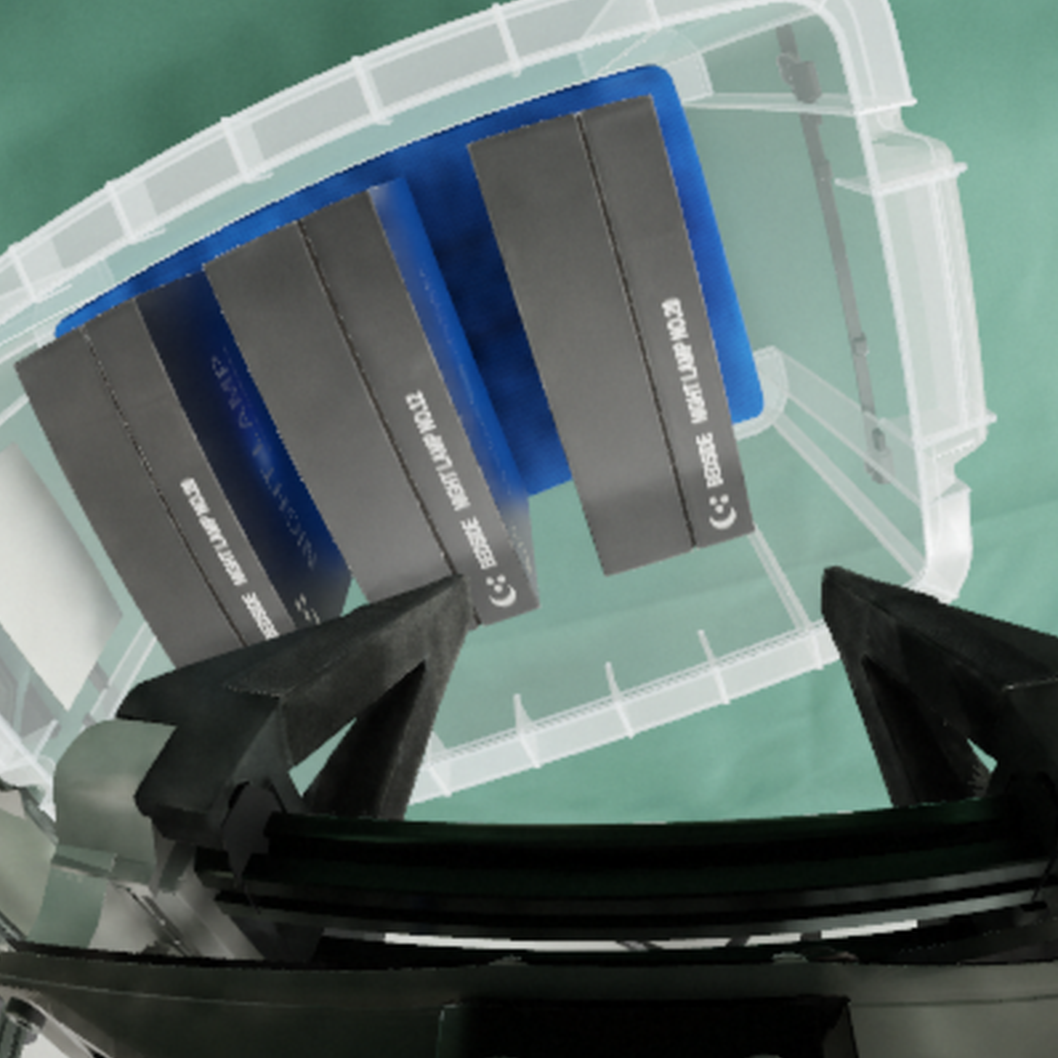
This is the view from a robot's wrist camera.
breadth of the grey box seen at column 607, row 469 = 3.1 cm
